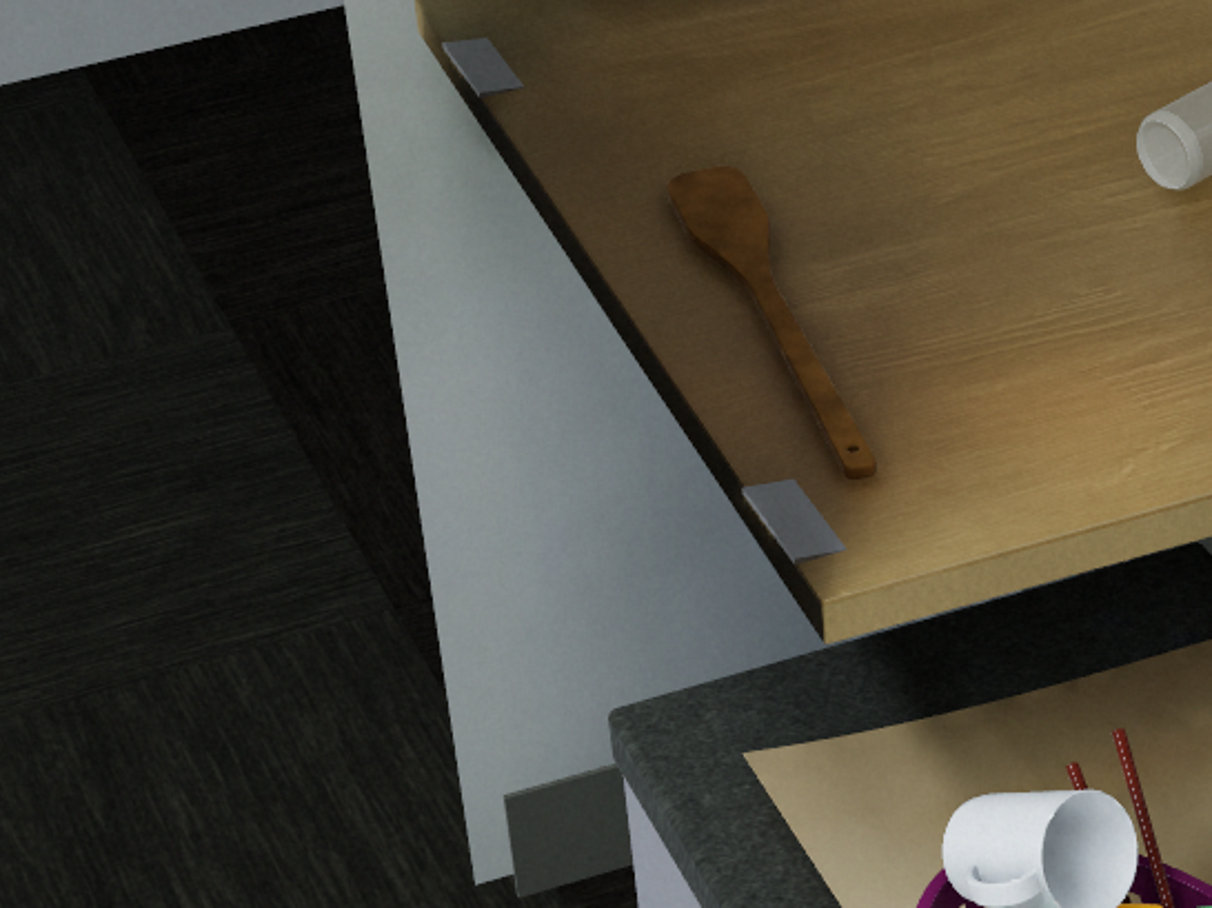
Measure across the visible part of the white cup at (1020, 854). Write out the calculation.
Physical size ≈ 9.9 cm
Endpoints: (943, 854), (1138, 854)
Size in pixels = 1138 - 943 = 195 px
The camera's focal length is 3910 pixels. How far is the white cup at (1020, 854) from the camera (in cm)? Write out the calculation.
Depth = focal length · physical size / size in pixels = 3910 · 9.9 / 195 = 198.5 cm
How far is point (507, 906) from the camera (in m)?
2.99
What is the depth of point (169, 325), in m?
3.67
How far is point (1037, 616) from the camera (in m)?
2.31
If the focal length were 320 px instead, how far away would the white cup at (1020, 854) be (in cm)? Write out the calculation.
Depth = focal length · physical size / size in pixels = 320 · 9.9 / 195 = 16.2 cm
